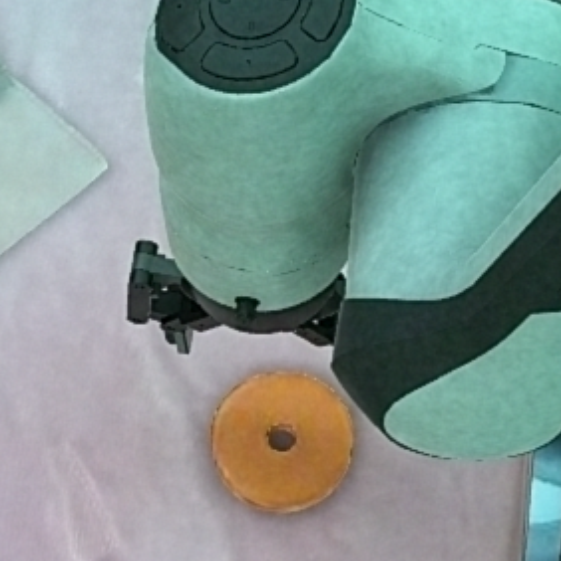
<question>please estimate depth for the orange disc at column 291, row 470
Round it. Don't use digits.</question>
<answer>Eighty-two centimetres.</answer>
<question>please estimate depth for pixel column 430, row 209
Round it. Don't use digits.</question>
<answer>Forty-eight centimetres.</answer>
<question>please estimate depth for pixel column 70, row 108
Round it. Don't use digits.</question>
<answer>Ninety-four centimetres.</answer>
